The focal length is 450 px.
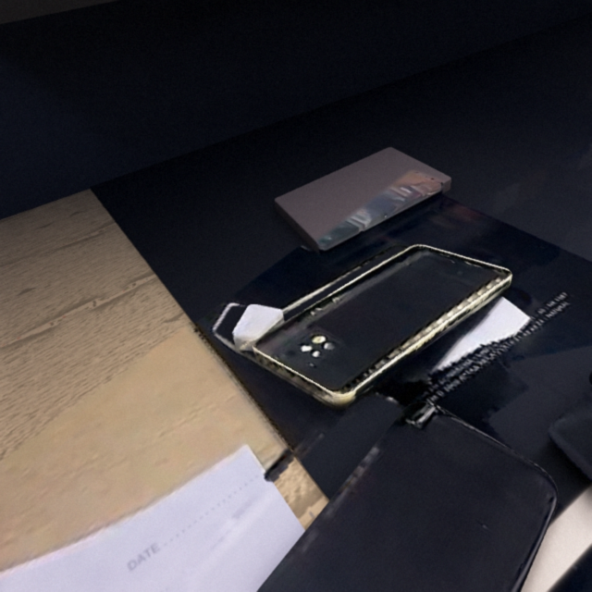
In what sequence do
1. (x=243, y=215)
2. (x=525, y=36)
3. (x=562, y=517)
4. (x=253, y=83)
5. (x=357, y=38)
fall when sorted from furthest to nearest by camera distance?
(x=525, y=36), (x=357, y=38), (x=253, y=83), (x=243, y=215), (x=562, y=517)

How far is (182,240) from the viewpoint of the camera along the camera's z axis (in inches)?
17.48

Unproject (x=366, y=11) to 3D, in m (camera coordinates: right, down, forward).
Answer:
(0.109, -0.440, 0.689)

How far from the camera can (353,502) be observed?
0.20 metres

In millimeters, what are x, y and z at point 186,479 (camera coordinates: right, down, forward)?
(-61, 102, 249)

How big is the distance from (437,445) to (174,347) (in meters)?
0.20

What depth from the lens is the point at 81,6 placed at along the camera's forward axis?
374 mm

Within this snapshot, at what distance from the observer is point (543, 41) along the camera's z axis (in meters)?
0.85

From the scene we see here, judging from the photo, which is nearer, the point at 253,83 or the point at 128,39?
the point at 128,39

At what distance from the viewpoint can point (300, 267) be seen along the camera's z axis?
383 mm

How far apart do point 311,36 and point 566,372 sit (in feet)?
1.96

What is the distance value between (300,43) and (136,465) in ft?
2.04

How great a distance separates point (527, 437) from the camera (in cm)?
23.8

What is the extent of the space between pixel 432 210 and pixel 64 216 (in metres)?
0.42

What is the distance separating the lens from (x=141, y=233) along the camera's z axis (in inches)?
18.37

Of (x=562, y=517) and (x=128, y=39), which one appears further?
(x=128, y=39)

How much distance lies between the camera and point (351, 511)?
19.9 cm
